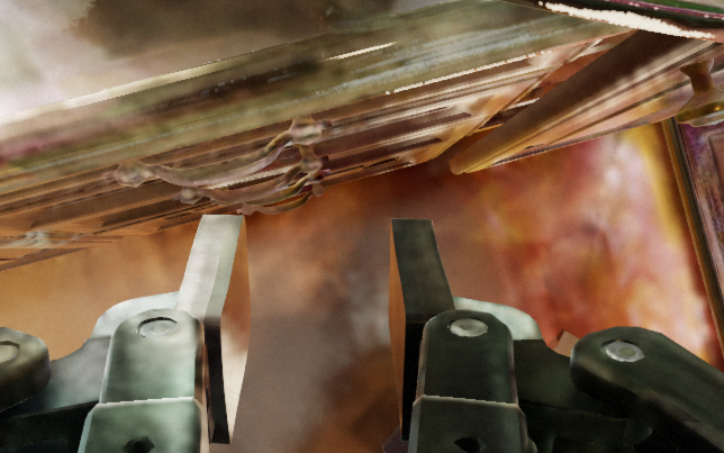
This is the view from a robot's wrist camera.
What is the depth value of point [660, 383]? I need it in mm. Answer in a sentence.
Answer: The estimated depth of point [660, 383] from the camera is 103 mm.
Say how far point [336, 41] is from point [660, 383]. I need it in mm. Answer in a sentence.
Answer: The segment joining point [336, 41] and point [660, 383] has a length of 171 mm.
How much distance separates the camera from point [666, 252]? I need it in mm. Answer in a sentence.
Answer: The photo places point [666, 252] at a depth of 1185 mm.
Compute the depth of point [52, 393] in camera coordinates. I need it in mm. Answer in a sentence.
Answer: From where the picture was taken, point [52, 393] is about 110 mm away.
